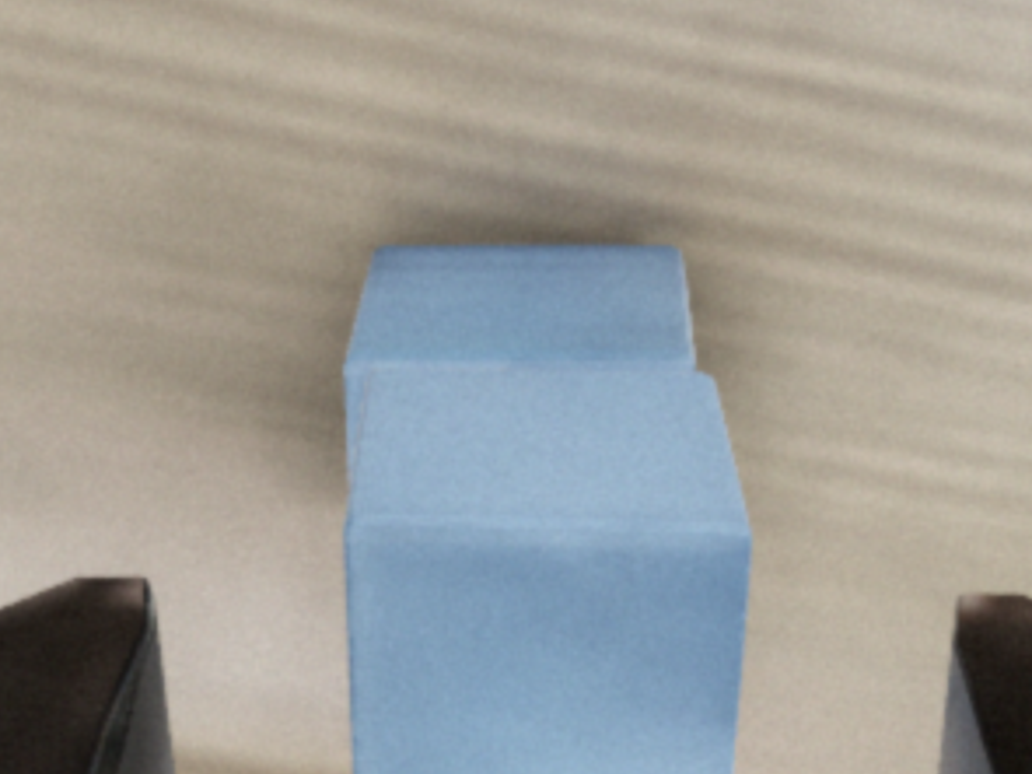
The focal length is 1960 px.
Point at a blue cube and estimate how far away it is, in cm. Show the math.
Position in the image: (561, 688)
Edges: (346, 604), (747, 604)
Span in pixels = 747 - 346 = 401 px
Real span: about 2.9 cm
Depth = focal length * real span / span in pixels = 1960 * 2.9 / 401 = 14.2 cm
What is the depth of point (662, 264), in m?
0.180
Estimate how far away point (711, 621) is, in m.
0.143
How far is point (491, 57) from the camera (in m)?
0.177
